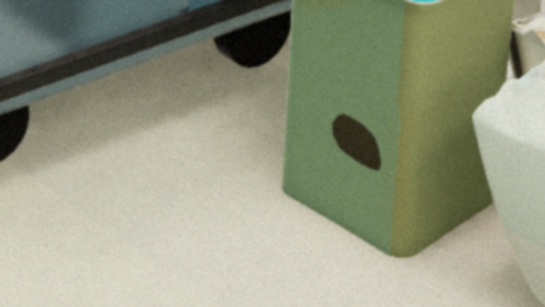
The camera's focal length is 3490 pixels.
Query: Depth of pixel <515, 227> from the viewer (metres)?
Result: 4.45 m
Query: More than 2 m between the camera and pixel <144, 15>?
Result: yes
Query: If I'm looking through this camera, how far away is pixel <58, 79> (metres)?
Result: 4.71 m
Query: Tell me how far into the scene pixel <31, 70> sits, measured from the camera. (Unit: metres)
Result: 4.67 m
